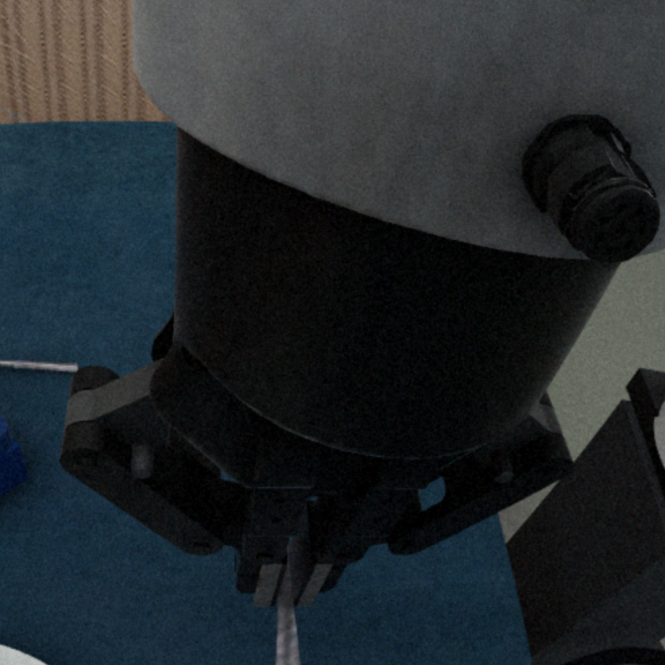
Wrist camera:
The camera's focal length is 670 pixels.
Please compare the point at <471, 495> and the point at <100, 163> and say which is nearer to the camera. point at <471, 495>
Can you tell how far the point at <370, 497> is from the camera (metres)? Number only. 0.151
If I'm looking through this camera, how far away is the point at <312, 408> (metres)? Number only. 0.098
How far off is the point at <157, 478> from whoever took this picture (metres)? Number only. 0.152
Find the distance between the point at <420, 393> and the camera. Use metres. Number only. 0.093
